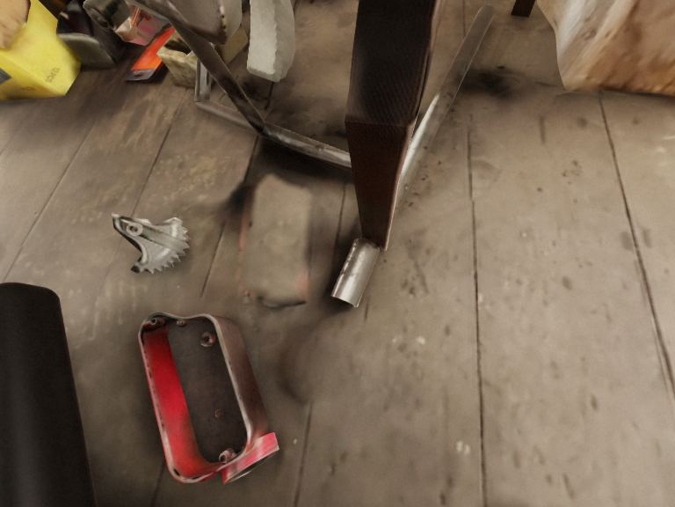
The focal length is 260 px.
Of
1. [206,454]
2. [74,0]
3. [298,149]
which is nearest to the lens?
[206,454]

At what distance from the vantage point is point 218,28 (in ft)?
0.542

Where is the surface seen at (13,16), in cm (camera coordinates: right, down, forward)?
(-60.2, -44.0, 47.8)

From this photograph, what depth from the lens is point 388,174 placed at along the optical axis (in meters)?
0.196

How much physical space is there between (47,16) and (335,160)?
2.434ft

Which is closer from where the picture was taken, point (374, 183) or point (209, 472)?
point (374, 183)

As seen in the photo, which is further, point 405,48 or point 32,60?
point 32,60

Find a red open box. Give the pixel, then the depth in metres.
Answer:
(209, 356), 0.327 metres

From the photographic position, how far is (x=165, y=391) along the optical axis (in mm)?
294

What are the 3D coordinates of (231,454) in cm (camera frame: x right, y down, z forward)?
(-10.7, 20.3, 26.0)

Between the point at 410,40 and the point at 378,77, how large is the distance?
0.023 m

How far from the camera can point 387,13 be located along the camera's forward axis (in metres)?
0.141

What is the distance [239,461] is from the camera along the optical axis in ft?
0.838

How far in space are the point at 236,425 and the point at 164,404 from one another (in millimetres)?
82

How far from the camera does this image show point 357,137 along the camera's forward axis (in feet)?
0.566

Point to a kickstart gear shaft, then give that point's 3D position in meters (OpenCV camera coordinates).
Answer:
(142, 233), at (-0.267, -0.027, 0.353)

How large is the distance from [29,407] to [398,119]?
410 mm

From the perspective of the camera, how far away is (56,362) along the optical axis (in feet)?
0.936

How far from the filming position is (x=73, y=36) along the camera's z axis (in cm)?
54.3
